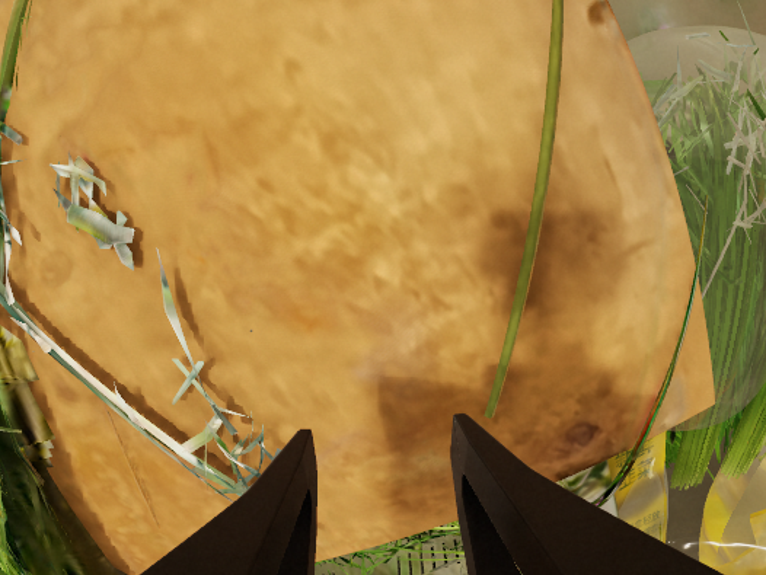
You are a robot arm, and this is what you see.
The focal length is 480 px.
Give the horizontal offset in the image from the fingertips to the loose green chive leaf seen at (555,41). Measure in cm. right by 5.6 cm
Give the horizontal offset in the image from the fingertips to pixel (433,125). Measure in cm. right by 1.8 cm
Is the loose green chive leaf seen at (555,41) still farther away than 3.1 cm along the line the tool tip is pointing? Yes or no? yes
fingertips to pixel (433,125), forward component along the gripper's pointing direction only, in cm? about 6.3 cm
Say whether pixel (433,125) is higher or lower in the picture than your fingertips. higher
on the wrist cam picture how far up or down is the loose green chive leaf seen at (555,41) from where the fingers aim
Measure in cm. up by 9.6 cm
